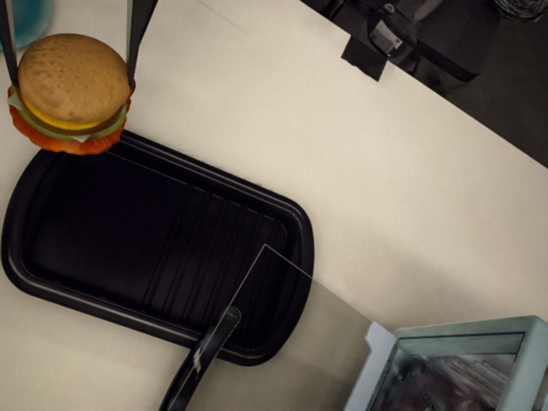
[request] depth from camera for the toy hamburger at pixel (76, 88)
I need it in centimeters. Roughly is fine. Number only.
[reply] 34
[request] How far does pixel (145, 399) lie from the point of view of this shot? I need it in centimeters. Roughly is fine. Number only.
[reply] 44
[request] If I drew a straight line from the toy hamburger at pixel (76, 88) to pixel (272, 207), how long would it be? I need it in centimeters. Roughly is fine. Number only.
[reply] 21
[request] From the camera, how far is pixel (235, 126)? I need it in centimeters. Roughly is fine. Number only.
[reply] 53
